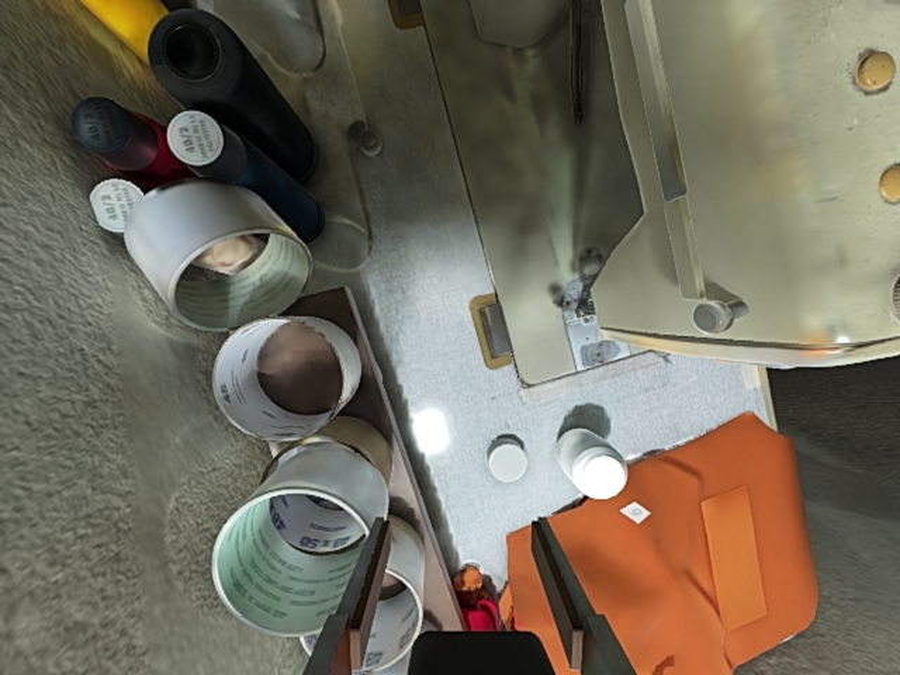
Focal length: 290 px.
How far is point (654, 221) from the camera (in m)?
0.155
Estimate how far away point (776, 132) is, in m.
0.098
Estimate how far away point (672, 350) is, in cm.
17.0
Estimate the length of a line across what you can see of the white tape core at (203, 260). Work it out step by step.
Physical span ~ 7.6 cm
Edges: (159, 293), (272, 210)
Span in the image = sqrt((272 - 159)**2 + (293 - 210)**2) = 140 px
